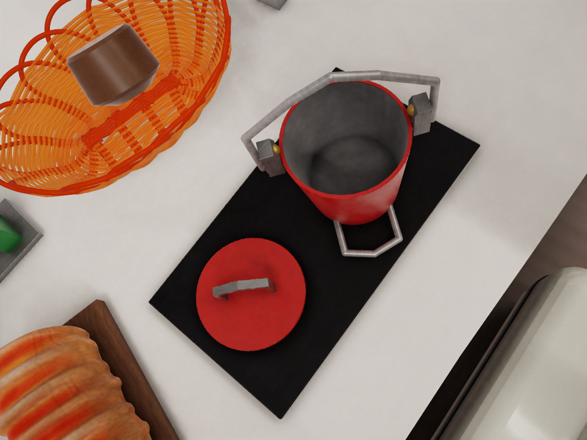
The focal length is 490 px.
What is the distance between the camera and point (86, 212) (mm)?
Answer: ~338 mm
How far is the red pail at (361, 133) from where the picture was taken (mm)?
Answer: ~290 mm
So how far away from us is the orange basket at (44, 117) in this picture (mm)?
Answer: ~342 mm
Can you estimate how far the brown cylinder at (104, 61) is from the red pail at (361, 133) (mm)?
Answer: ~165 mm
